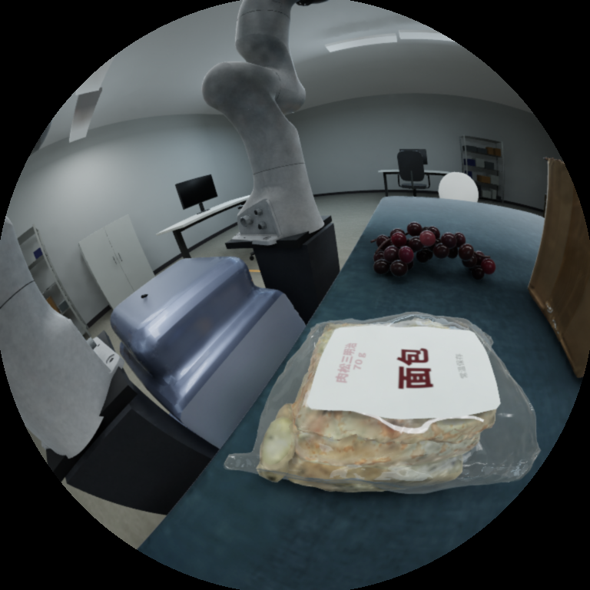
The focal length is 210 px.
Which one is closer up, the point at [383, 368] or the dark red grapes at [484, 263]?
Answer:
point at [383, 368]
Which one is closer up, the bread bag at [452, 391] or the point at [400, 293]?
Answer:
bread bag at [452, 391]
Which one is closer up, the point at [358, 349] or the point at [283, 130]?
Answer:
point at [358, 349]
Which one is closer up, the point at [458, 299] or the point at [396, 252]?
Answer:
point at [458, 299]
